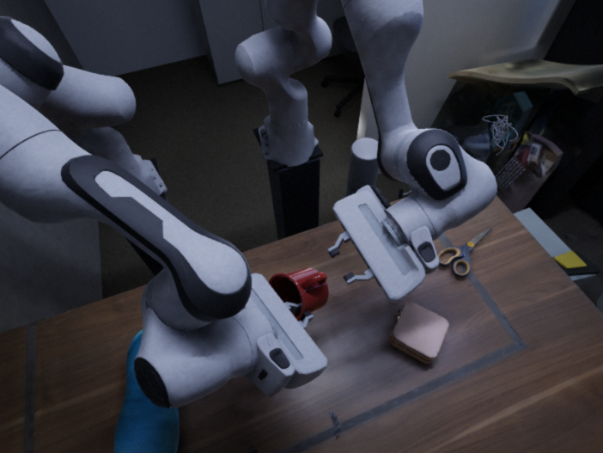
> need distance the scissors at (462, 254) to the pink jewelry box at (423, 339)
Tell me briefly.
Somewhere around 27.0 cm.
> distance camera the pink jewelry box at (423, 339)
Tell me briefly.
Its depth is about 77.6 cm.
> I'm wondering how far the point at (548, 105) is from the point at (479, 186). Tell me briefly.
It comes to 156.7 cm.
> What is the distance between the camera and the scissors at (462, 254)? Tell me briefly.
The scissors at (462, 254) sits about 92.7 cm away.
